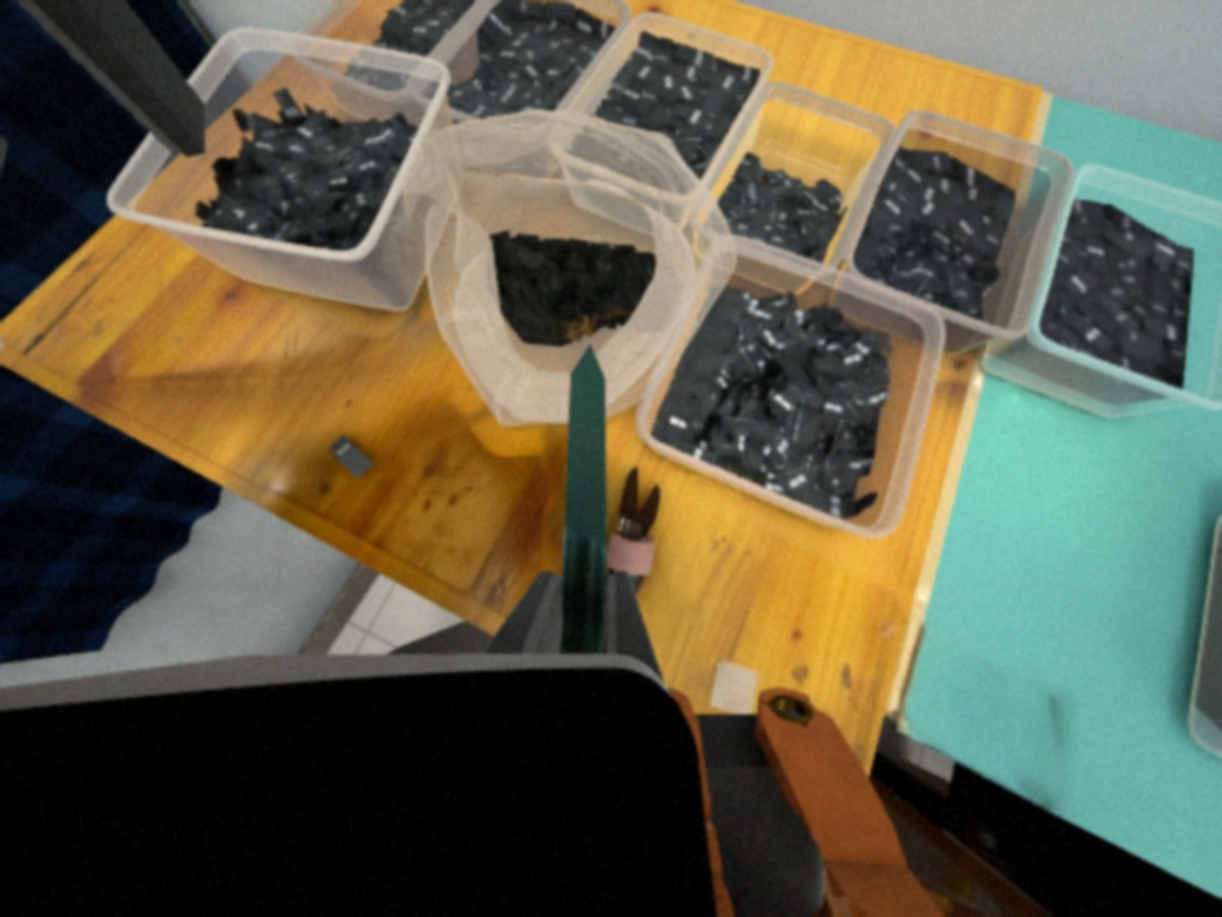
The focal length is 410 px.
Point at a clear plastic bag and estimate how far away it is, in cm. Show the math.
Pixel: (585, 161)
Endpoints: (536, 109), (621, 410)
Apparent size = sqrt((621 - 536)**2 + (410 - 109)**2) = 313 px
Physical size ~ 17.4 cm
Depth = focal length * physical size / apparent size = 410 * 17.4 / 313 = 22.8 cm
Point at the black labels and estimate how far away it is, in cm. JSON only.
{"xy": [1146, 287], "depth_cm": 28.4}
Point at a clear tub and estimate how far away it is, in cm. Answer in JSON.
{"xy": [863, 297], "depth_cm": 26.7}
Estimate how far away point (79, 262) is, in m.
0.32
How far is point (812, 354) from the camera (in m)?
0.28
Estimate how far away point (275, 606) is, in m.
0.72
